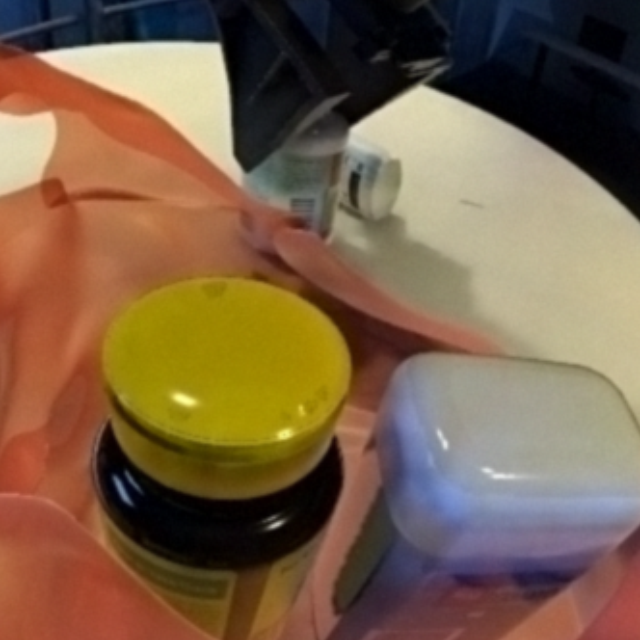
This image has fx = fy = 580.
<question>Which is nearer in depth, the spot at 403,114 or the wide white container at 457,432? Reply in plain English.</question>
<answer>Closer: the wide white container at 457,432</answer>
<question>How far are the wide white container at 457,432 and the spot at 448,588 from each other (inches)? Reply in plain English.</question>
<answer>Straight line: 1.5 inches.</answer>
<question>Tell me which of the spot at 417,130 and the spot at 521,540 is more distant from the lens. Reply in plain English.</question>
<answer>The spot at 417,130, it's more distant.</answer>
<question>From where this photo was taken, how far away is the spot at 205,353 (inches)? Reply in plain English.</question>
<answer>Somewhere near 3.4 inches.</answer>
